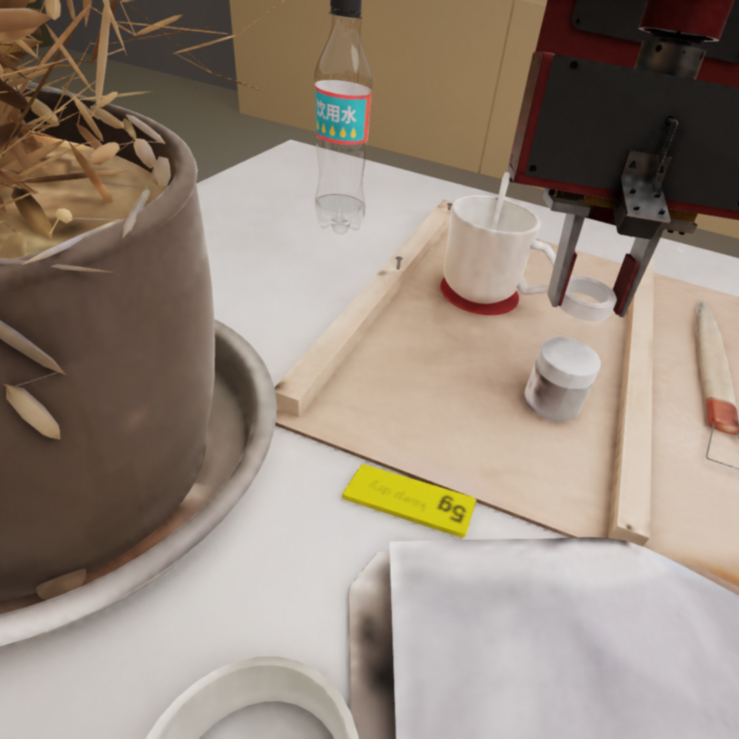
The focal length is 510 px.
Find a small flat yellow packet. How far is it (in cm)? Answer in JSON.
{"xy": [428, 497], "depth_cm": 34.6}
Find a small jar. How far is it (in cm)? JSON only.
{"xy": [560, 404], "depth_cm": 40.8}
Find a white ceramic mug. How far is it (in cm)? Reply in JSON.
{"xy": [485, 258], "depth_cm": 49.0}
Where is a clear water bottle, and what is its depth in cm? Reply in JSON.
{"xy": [336, 119], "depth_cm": 53.6}
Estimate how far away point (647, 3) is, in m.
0.295
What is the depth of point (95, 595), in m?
0.235
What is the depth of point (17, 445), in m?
0.187
